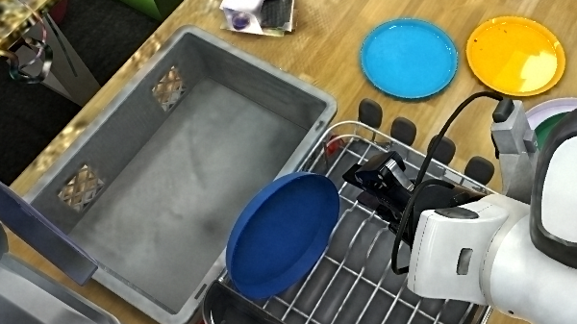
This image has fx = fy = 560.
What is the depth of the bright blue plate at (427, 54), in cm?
102.2
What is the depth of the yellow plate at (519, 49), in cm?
101.7
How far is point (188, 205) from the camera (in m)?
0.89
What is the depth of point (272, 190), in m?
0.66
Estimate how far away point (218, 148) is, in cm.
93.7
